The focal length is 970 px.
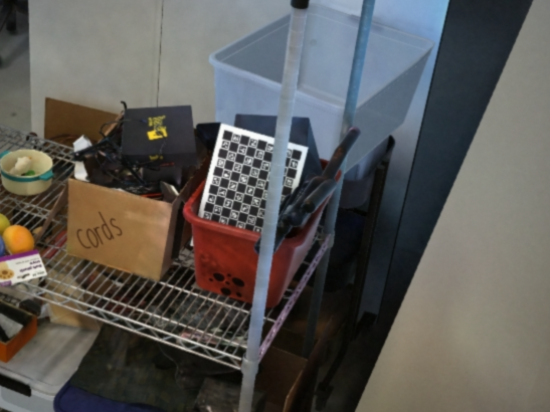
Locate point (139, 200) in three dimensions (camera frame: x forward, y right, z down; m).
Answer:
(2.061, -0.287, -0.012)

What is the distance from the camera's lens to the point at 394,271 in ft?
11.409

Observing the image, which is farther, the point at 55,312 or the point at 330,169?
the point at 55,312

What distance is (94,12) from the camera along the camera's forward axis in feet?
10.118

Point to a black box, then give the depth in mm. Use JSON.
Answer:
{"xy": [183, 142], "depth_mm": 2120}

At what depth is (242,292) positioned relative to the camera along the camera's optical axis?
2.102 m

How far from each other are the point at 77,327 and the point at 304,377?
2.232 ft

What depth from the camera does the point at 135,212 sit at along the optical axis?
81.87 inches

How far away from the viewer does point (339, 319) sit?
9.637 feet

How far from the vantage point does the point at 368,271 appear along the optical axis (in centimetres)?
313.7

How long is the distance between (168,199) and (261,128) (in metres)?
0.254

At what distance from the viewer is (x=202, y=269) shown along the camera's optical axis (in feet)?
6.890

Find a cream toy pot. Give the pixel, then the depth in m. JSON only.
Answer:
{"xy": [29, 185], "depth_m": 2.341}

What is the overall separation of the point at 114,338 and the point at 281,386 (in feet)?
1.563

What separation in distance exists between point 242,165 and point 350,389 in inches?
45.31

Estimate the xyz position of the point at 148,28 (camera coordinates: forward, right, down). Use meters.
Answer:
(3.042, -0.396, -0.555)

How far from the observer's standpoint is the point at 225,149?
2060 millimetres

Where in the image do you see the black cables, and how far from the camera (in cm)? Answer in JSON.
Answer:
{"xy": [80, 157], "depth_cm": 211.1}

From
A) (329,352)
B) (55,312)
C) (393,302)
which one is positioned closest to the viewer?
(55,312)

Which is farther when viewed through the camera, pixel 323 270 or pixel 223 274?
pixel 323 270
